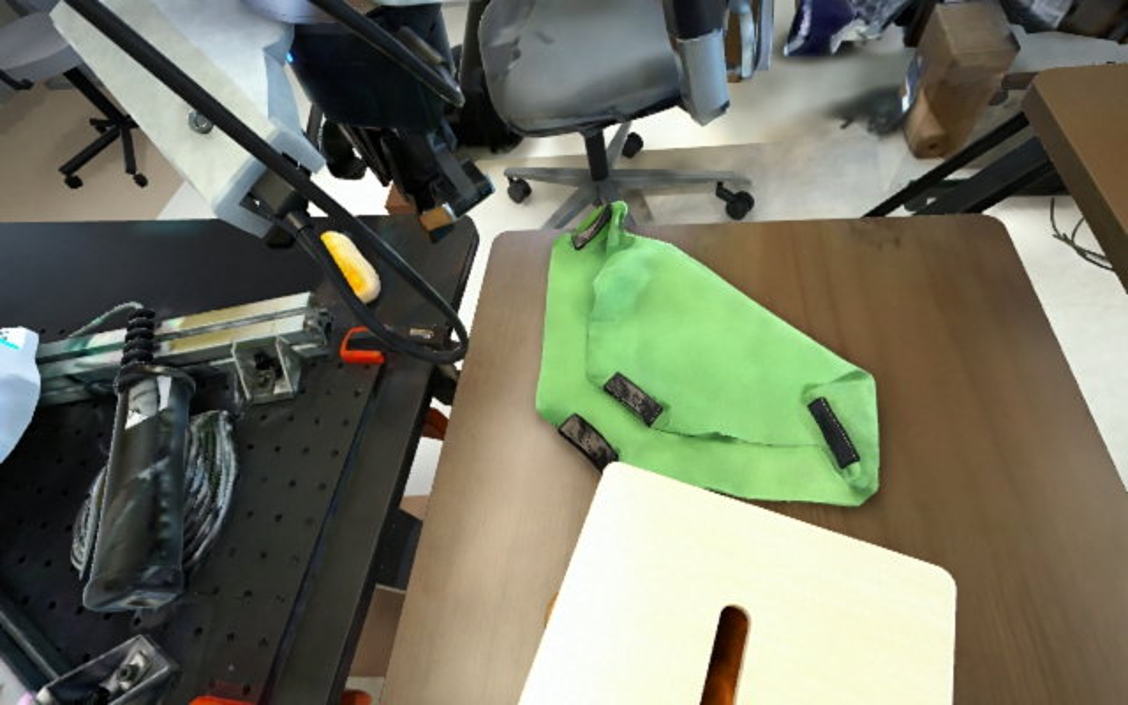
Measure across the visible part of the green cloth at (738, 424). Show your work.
True size ≈ 28.2 cm
Edge pixels: (548, 292), (853, 505)
Size in the image = √((853 - 548)² + (505 - 292)²) = 372 px
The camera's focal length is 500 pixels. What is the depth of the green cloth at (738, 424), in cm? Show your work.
Depth = focal length · true size / size in the image = 500 · 28.2 / 372 = 37.9 cm
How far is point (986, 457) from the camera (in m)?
0.327
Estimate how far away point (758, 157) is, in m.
1.513
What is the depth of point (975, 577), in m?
0.294
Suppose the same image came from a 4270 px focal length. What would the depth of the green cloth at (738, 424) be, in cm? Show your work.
Depth = focal length · true size / size in the image = 4270 · 28.2 / 372 = 323.7 cm
